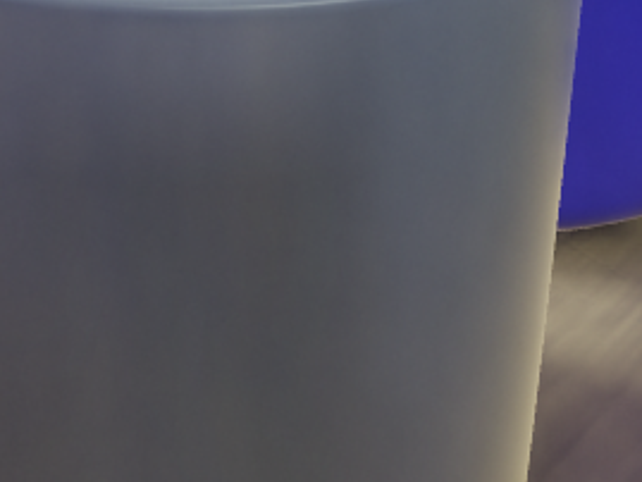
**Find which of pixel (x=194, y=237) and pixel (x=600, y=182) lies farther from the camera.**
Pixel (x=600, y=182)

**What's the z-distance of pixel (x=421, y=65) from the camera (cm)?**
Approximately 11.7 cm

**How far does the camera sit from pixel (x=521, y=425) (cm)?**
Approximately 15.9 cm

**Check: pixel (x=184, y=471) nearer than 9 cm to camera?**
No

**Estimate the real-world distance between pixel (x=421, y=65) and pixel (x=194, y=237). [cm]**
Approximately 2.3 cm

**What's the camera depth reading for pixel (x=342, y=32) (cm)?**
Approximately 11.1 cm

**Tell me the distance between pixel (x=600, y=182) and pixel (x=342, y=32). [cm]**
Approximately 12.1 cm

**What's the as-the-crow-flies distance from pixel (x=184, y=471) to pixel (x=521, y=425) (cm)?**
Approximately 4.6 cm

